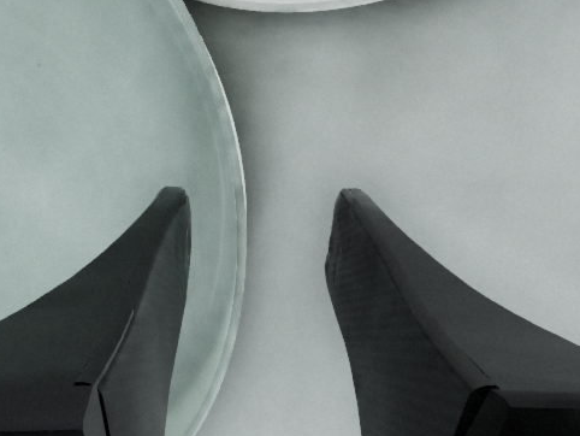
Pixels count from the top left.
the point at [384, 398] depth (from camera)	3.3 inches.
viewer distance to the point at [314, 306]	6.0 inches.
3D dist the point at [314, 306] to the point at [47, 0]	4.3 inches.
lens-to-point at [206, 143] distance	5.1 inches.
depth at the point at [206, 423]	6.4 inches.
